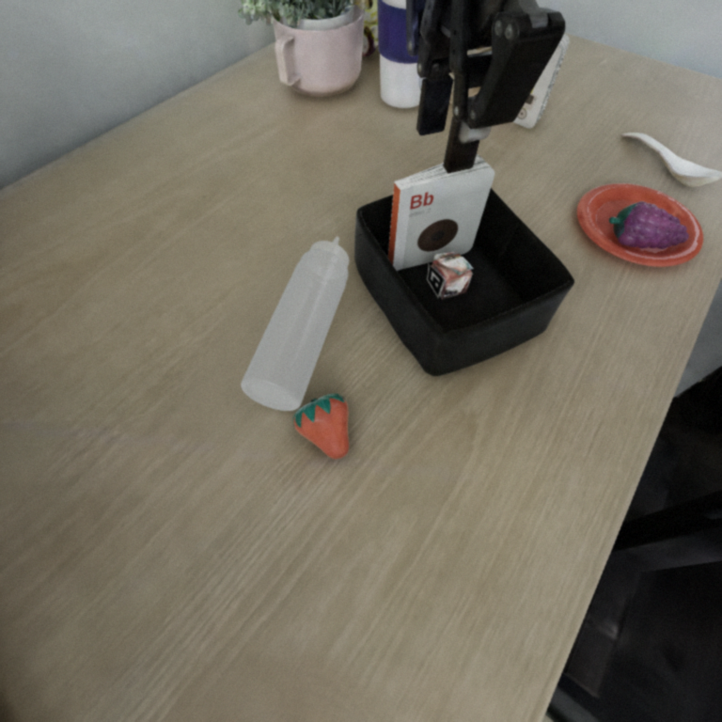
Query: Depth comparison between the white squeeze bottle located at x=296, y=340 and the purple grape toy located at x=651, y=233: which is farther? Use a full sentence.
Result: Comparing how far the white squeeze bottle located at x=296, y=340 and the purple grape toy located at x=651, y=233 are from the camera, the farther is the purple grape toy.
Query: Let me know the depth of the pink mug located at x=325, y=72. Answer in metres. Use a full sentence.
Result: From the lens, the pink mug located at x=325, y=72 is about 0.581 m away.
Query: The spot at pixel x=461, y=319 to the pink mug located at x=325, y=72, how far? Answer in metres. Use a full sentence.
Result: The straight-line distance between the spot at pixel x=461, y=319 and the pink mug located at x=325, y=72 is 0.427 m.
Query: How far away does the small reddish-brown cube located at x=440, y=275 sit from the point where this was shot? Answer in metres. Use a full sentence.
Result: The z-distance from the camera to the small reddish-brown cube located at x=440, y=275 is 0.385 m.
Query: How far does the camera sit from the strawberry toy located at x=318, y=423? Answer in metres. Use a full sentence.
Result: The distance from the camera to the strawberry toy located at x=318, y=423 is 0.312 m.
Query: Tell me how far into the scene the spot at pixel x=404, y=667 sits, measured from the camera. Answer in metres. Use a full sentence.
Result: From where the picture was taken, the spot at pixel x=404, y=667 is about 0.269 m away.
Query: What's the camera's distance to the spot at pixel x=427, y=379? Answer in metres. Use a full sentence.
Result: From the viewpoint of this photo, the spot at pixel x=427, y=379 is 0.377 m away.
